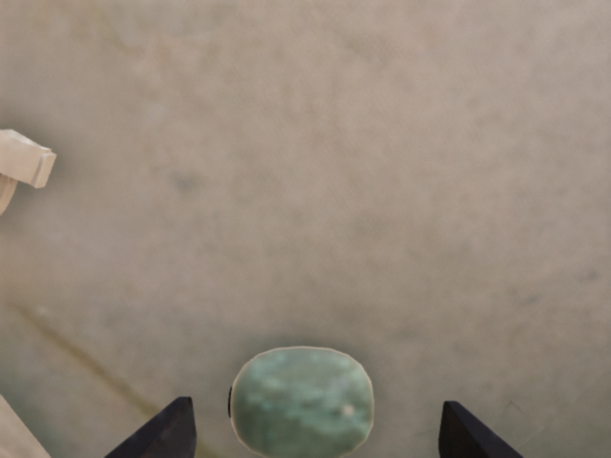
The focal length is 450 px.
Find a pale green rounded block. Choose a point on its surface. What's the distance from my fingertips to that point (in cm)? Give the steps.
Where the fingertips would meet: pixel (316, 419), depth ≈ 10.5 cm
Pale green rounded block: pixel (278, 388), depth ≈ 10.3 cm
Forward = object depth - fingertip depth = 10.3 - 10.5 = -0.2 cm
Right of the fingertips ≈ -0.9 cm
Down from the fingertips ≈ -0.8 cm
Straight-line distance = √(forward² + right² + down²) = √((-0.2)² + (-0.9)² + (-0.8)²) = 1.2 cm
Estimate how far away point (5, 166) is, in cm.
10.2
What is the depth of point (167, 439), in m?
0.087
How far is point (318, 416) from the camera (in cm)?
10.1
